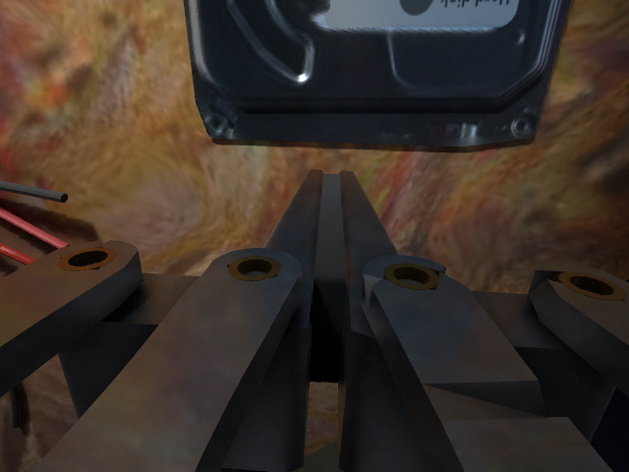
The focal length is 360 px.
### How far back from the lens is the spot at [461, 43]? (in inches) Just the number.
3.8

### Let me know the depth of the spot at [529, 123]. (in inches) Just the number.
4.3

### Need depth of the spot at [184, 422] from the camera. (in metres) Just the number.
0.022

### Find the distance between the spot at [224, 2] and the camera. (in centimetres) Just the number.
9.5

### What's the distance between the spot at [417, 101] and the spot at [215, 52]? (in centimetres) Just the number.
5.8

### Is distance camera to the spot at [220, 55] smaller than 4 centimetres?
no

